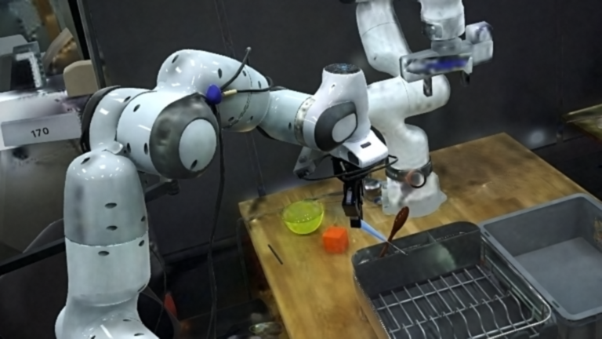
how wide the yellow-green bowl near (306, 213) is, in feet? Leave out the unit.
0.4
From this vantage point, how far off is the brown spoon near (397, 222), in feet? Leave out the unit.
5.3
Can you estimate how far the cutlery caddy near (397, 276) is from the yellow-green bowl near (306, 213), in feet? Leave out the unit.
1.7
